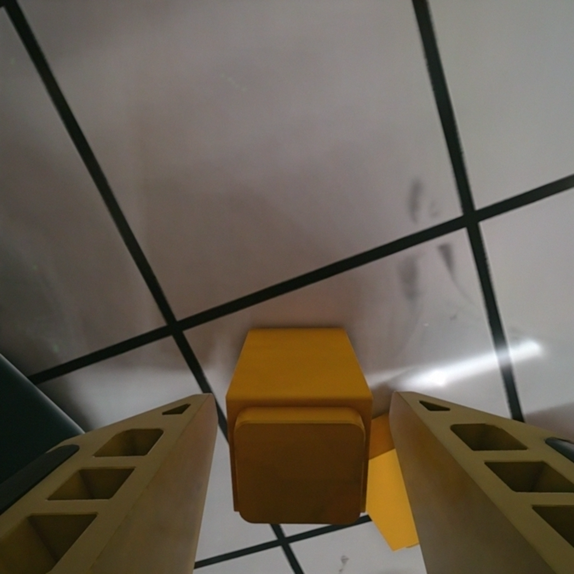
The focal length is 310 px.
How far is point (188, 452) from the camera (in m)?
0.069
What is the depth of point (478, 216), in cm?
9.2
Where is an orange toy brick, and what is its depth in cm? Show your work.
Pixel: (306, 453)
Edge pixels: (227, 426), (371, 426)
Apparent span = 371 - 227 = 144 px
Real span ≈ 3.1 cm
Distance from the camera = focal length · real span / apparent span = 310 · 3.1 / 144 = 6.7 cm
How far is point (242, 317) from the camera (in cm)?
10.2
